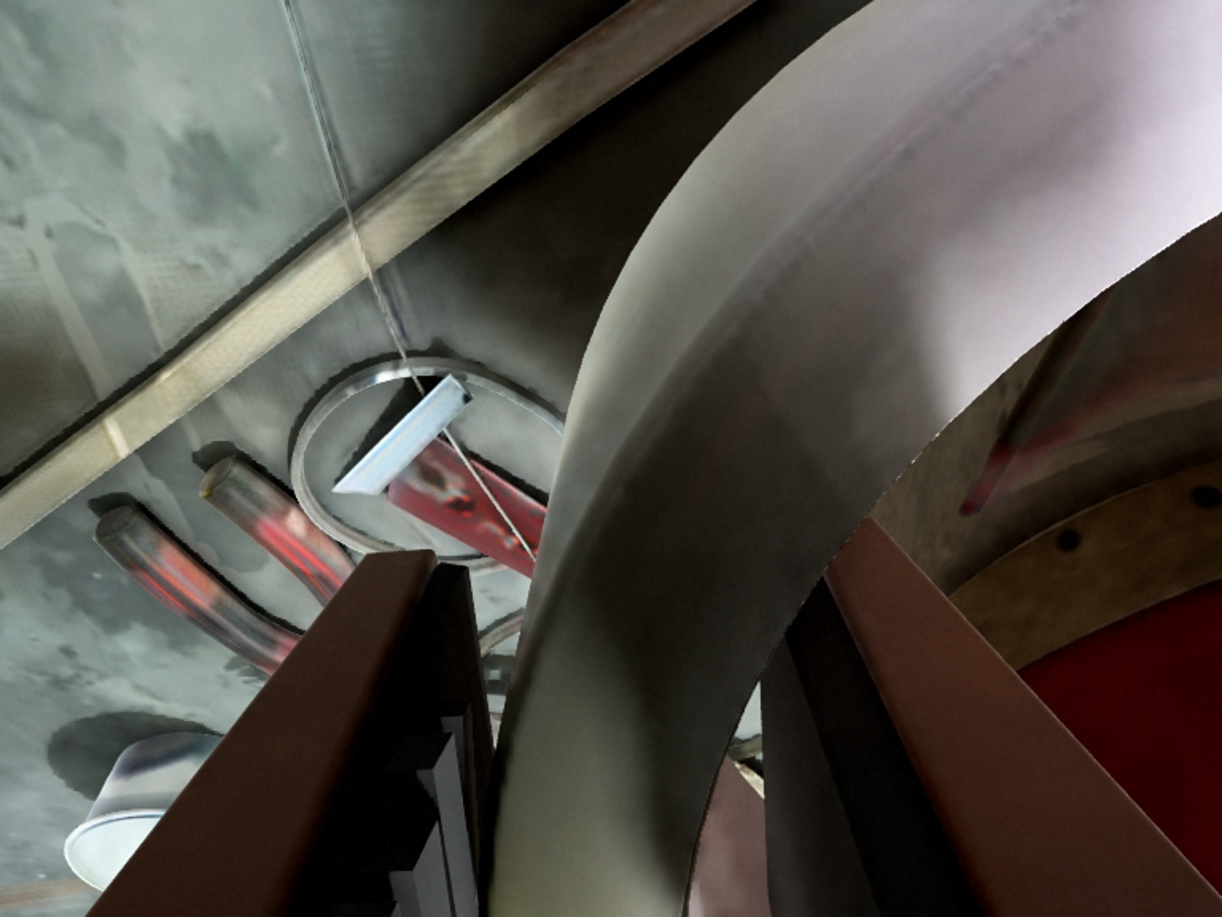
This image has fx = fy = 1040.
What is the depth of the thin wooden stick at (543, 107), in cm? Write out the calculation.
Physical size ≈ 1.5 cm
Edges: (523, 79), (561, 133)
Apparent size = √((561 − 523)² + (133 − 79)²) = 66 px
Depth = focal length × physical size / apparent size = 1040 × 1.5 / 66 = 23.6 cm
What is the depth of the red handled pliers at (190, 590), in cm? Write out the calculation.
Physical size ≈ 1.7 cm
Edges: (175, 611), (207, 570)
Apparent size = √((207 − 175)² + (611 − 570)²) = 52 px
Depth = focal length × physical size / apparent size = 1040 × 1.7 / 52 = 34.0 cm
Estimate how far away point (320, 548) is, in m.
0.340
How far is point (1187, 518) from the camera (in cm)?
18.1
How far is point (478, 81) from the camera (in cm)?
24.8
